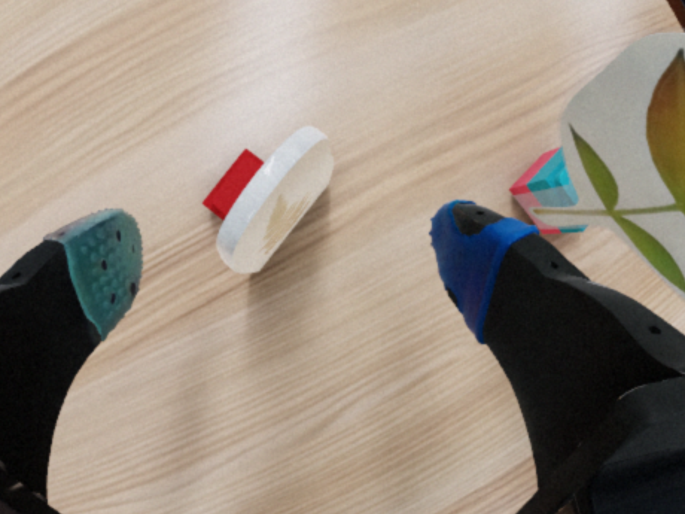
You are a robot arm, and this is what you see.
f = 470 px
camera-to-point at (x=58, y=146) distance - 21.1cm
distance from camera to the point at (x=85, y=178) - 21.3cm
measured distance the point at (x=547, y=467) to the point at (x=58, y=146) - 24.9cm
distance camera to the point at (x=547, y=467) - 8.5cm
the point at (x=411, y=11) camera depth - 23.3cm
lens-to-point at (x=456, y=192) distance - 23.7cm
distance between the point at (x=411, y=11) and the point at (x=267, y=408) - 22.3cm
